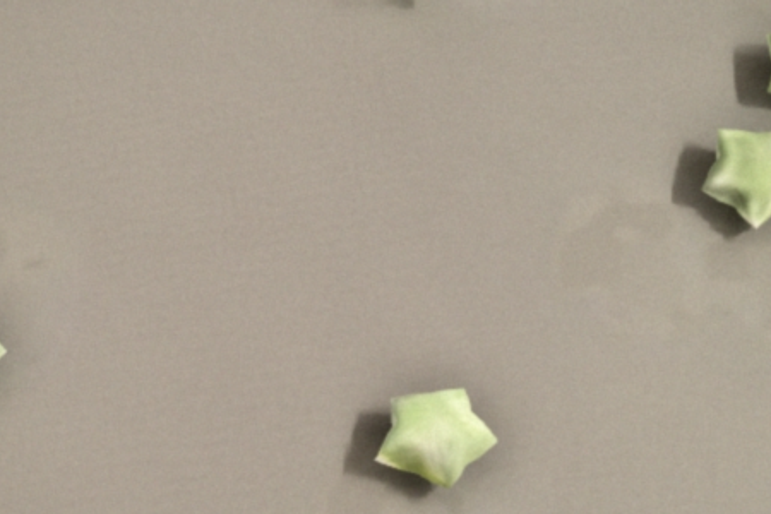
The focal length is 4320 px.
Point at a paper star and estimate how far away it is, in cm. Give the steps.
Position in the image: (458, 434)
Opposite edges: (392, 414), (486, 450)
Size in the image = √((486 - 392)² + (450 - 414)²) = 101 px
True size ≈ 1.4 cm
Depth = focal length · true size / size in the image = 4320 · 1.4 / 101 = 59.9 cm
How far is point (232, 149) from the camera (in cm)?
62.4
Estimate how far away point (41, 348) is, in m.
0.605
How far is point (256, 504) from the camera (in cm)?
59.2
